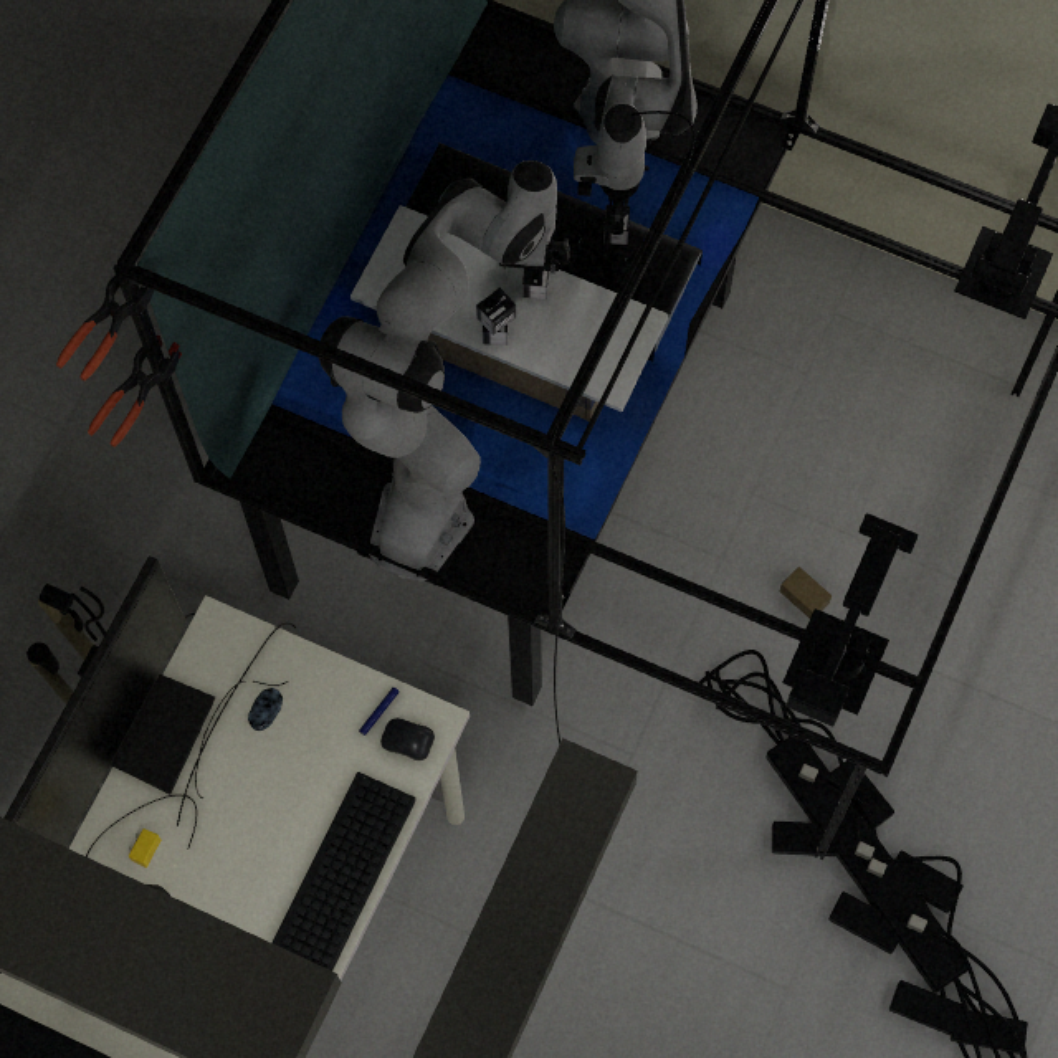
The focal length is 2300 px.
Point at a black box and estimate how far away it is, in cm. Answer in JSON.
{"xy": [493, 319], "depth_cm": 423.4}
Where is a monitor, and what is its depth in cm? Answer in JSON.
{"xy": [162, 724], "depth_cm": 427.4}
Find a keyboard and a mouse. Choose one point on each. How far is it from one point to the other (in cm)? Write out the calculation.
Keyboard: pixel (331, 896), depth: about 414.0 cm
Mouse: pixel (407, 744), depth: about 422.9 cm
Offset in the image plane: about 29.6 cm
Depth offset = 422.9 - 414.0 = 8.9 cm
Total distance = sqrt(offset in the image plane^2 + depth offset^2) = sqrt(29.6^2 + 8.9^2) = 30.9 cm
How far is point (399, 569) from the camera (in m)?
4.36
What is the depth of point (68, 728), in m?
3.90
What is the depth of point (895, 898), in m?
4.83
